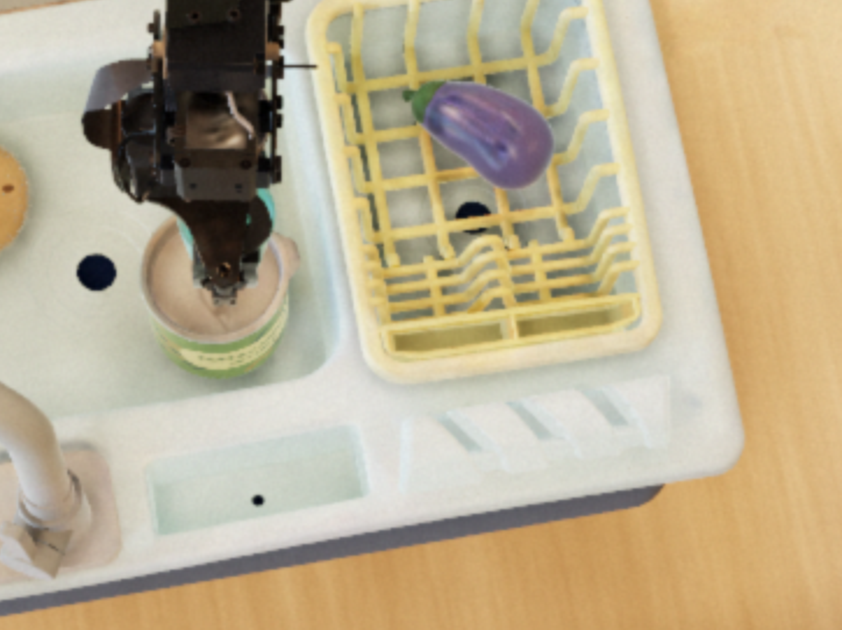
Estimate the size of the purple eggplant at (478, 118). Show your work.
Physical span: about 6.6 cm
Edges: (433, 81), (544, 172)
Apparent span = sqrt((544 - 433)^2 + (172 - 81)^2) = 144 px
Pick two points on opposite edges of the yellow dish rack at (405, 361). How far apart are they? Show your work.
Physical span: about 13.3 cm
Edges: (335, 198), (632, 145)
Apparent span = sqrt((632 - 335)^2 + (198 - 145)^2) = 302 px
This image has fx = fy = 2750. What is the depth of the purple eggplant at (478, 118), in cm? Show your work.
Depth = focal length * physical span / apparent span = 2750 * 6.6 / 144 = 126.0 cm
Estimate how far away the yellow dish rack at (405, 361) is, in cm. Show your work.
Depth = focal length * physical span / apparent span = 2750 * 13.3 / 302 = 121.1 cm
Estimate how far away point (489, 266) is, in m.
1.25
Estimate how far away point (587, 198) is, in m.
1.23
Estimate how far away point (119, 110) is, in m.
1.04
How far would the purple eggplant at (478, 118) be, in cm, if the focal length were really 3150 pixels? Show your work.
Depth = focal length * physical span / apparent span = 3150 * 6.6 / 144 = 144.4 cm
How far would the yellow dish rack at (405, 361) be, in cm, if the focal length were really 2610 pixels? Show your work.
Depth = focal length * physical span / apparent span = 2610 * 13.3 / 302 = 114.9 cm
